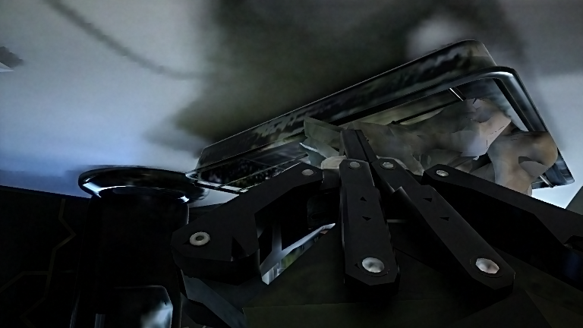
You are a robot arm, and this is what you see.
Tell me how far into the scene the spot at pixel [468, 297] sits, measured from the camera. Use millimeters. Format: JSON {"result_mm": 76}
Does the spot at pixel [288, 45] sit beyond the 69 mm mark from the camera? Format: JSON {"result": true}
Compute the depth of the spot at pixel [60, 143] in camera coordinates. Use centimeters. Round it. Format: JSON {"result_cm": 29}
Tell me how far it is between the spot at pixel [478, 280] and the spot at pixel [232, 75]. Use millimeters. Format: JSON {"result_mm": 157}
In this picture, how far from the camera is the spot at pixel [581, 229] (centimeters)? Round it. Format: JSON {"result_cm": 9}
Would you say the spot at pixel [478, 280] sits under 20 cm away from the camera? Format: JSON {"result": true}
